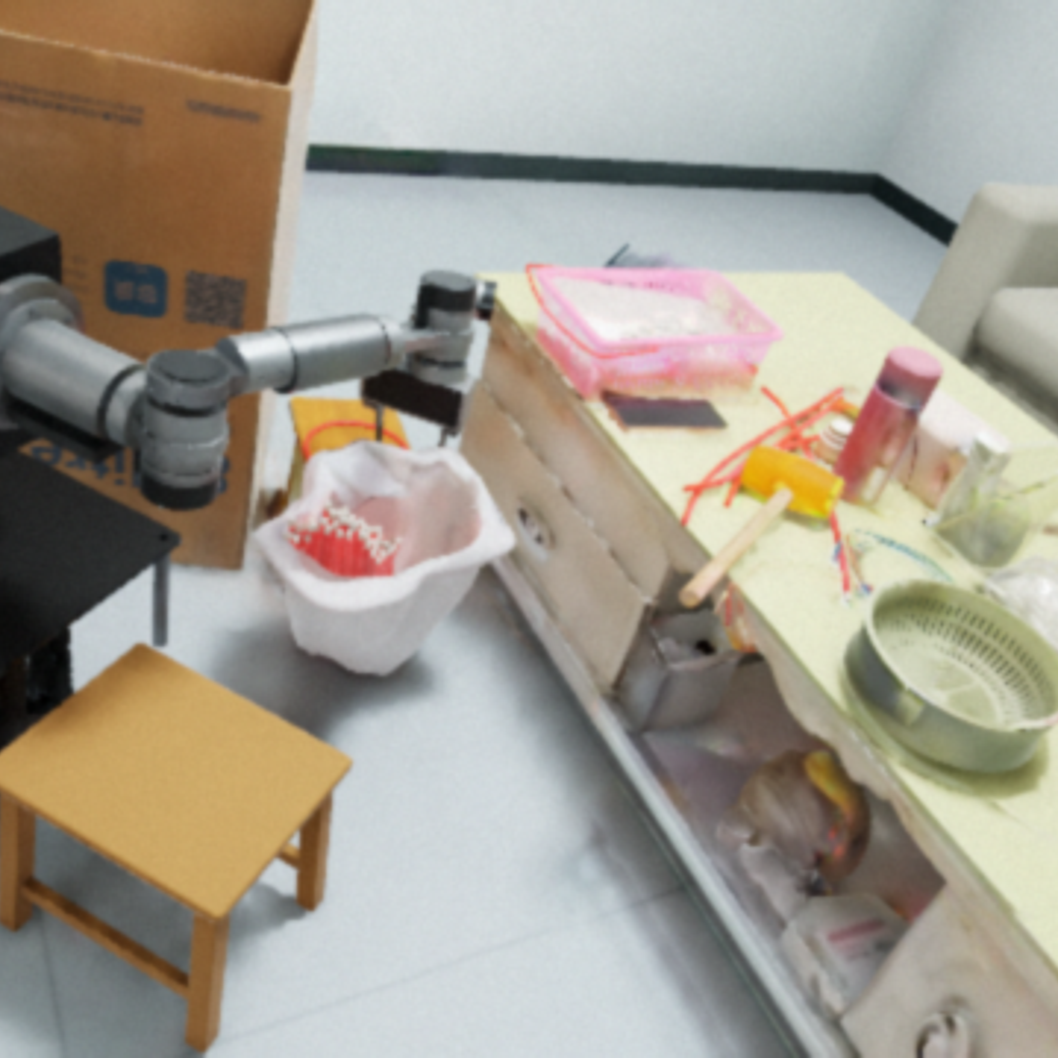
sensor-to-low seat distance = 1.19 metres
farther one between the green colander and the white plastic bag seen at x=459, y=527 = The white plastic bag
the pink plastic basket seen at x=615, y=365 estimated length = 0.33 metres
